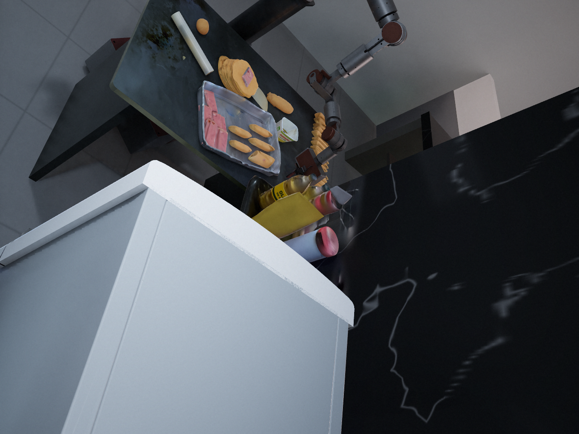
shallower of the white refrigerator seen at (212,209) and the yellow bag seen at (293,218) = white refrigerator
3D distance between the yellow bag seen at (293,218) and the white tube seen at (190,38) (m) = 0.93
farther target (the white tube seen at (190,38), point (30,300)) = white tube seen at (190,38)
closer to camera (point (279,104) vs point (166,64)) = point (166,64)
